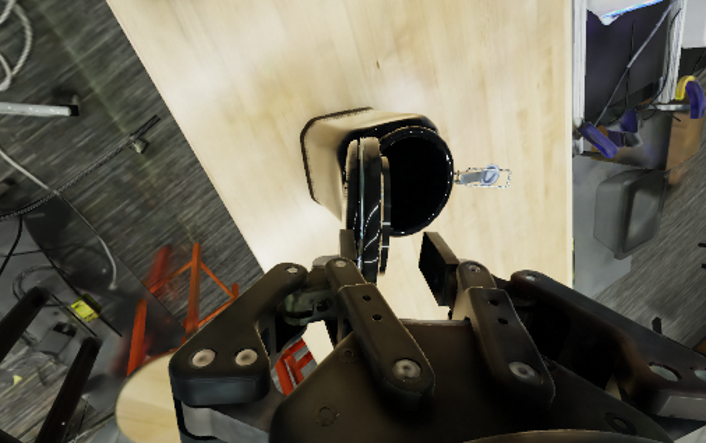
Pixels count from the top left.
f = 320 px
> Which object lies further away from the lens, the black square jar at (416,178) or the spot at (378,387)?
The black square jar at (416,178).
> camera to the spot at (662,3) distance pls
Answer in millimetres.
627 mm.
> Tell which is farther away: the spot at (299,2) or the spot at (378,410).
The spot at (299,2).
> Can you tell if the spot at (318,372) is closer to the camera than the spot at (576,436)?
No.
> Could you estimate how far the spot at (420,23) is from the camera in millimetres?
419 mm.
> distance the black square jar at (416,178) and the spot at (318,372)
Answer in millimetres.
337 mm.
